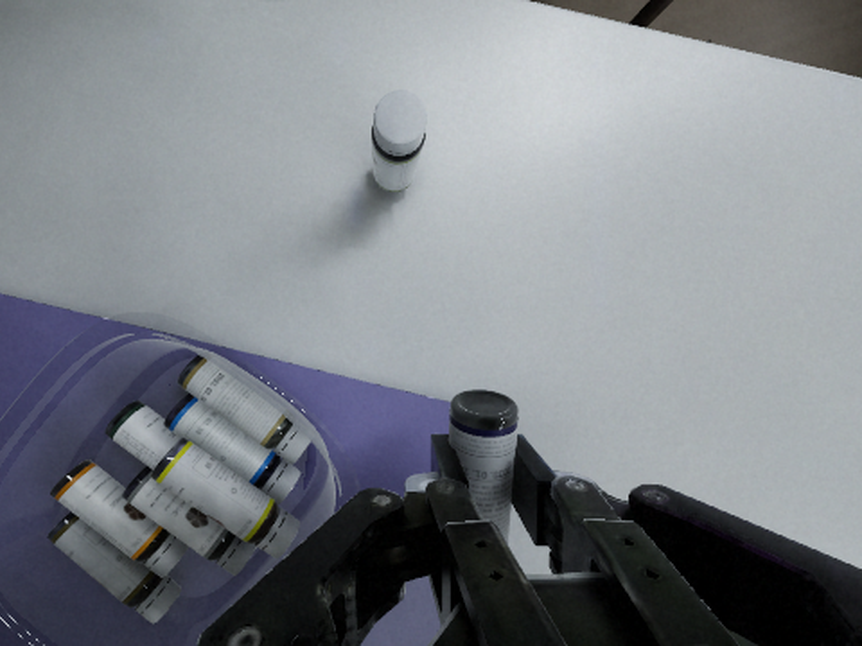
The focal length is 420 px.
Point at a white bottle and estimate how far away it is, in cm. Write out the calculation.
Location: (72, 532)
Endpoints: (61, 521), (148, 595)
Size in the image = sqrt((148 - 61)**2 + (595 - 521)**2) = 114 px
Actual size ~ 6.3 cm
Distance from the camera = focal length * actual size / size in the image = 420 * 6.3 / 114 = 23.2 cm
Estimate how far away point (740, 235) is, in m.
0.24
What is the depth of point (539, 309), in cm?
24.5
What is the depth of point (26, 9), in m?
0.23
